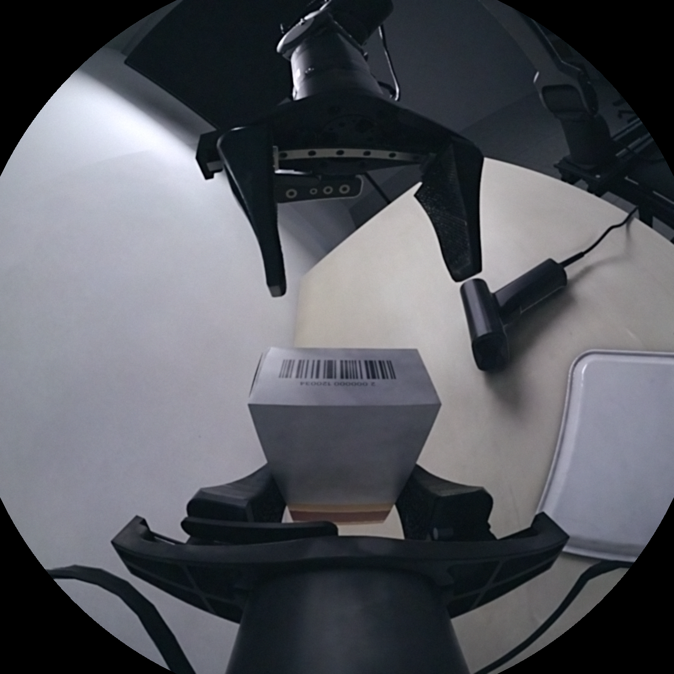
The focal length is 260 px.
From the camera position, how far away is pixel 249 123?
0.090 meters

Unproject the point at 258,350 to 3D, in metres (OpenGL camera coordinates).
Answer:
(-0.160, -0.028, -0.507)

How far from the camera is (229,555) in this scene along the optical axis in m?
0.046

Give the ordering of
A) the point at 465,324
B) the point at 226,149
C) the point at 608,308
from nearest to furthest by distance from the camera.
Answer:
the point at 226,149 → the point at 608,308 → the point at 465,324

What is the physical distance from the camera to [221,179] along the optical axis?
0.780 meters

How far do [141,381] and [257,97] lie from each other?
104.0 centimetres

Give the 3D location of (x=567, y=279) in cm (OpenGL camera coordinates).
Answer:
(29.6, 7.3, -23.0)

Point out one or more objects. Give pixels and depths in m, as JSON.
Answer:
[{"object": "black barcode scanner", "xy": [525, 294], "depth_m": 0.235}]

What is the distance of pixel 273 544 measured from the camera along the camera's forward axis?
0.049 metres

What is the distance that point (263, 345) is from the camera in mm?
528

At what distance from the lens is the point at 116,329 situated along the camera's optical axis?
27.2 cm

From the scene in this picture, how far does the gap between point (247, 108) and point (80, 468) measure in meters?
1.142

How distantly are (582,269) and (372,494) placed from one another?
36.0cm

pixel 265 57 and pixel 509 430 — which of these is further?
pixel 265 57

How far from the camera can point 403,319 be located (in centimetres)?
41.2

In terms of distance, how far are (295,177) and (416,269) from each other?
373 mm

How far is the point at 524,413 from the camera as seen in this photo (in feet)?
0.679

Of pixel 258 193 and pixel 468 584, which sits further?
pixel 258 193
